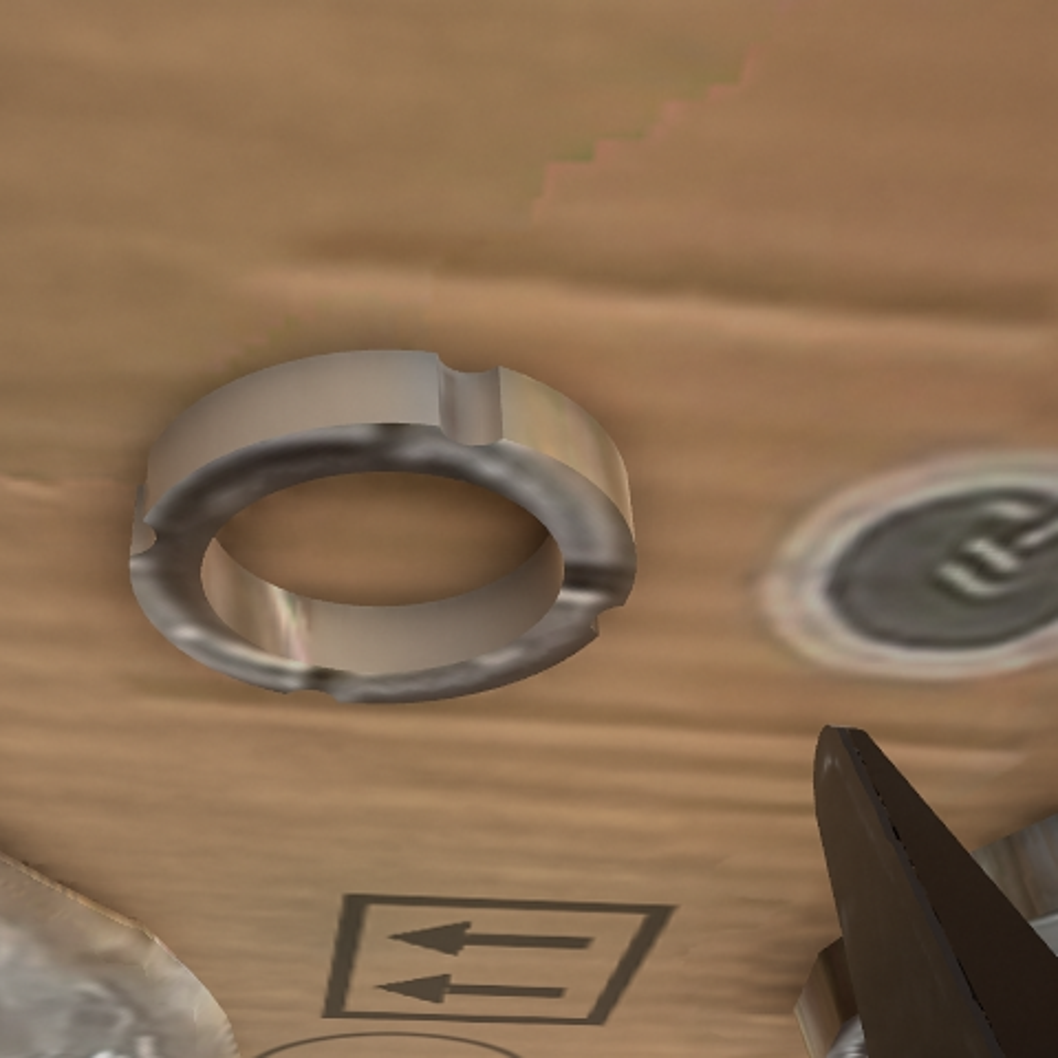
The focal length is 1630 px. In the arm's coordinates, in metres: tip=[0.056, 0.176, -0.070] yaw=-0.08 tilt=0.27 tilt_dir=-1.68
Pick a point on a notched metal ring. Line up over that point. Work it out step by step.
Notched metal ring: pixel (210, 470)
Going straight down, the gripper lands at: (372, 495)
Error right in the picture ≈ -0.011 m
Error up in the picture ≈ 0.012 m
Picture right, in the arm's axes = (cos(yaw), sin(yaw)) = (cos(-0.08), sin(-0.08)) = (0.997, -0.080)
Picture up, in the arm's axes = (-sin(yaw), cos(yaw)) = (0.080, 0.997)
Move = error right × picture right + error up × picture up = -0.011 × (0.997, -0.080) + 0.012 × (0.080, 0.997) = (-0.010, 0.013) m
New position = tip + move = (0.056, 0.176) + (-0.010, 0.013) = (0.046, 0.189) m
Length of the move = √((-0.010)² + 0.013²) = 0.016 m
Lined up to begin with (within 0.02 m)? 0.016 < 0.02, so yes
